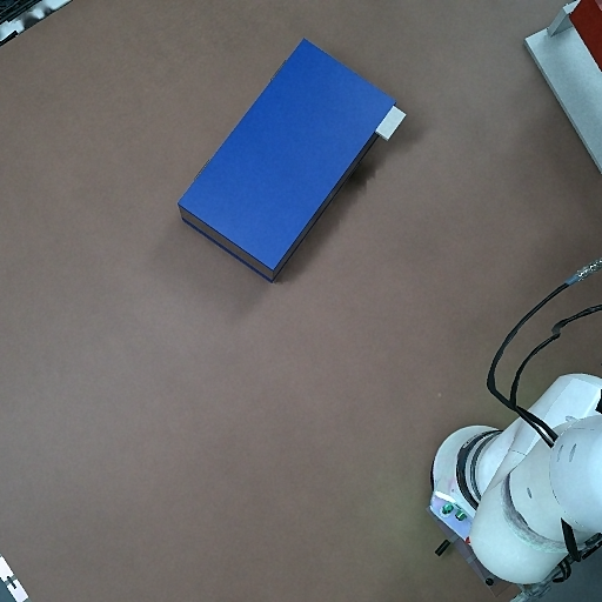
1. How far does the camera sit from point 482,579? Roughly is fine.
4 ft.
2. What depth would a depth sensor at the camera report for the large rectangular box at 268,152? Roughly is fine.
4 ft.
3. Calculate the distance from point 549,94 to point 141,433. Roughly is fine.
3 ft.
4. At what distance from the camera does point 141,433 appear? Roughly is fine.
4 ft.
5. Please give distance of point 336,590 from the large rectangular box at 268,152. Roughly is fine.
2 ft.
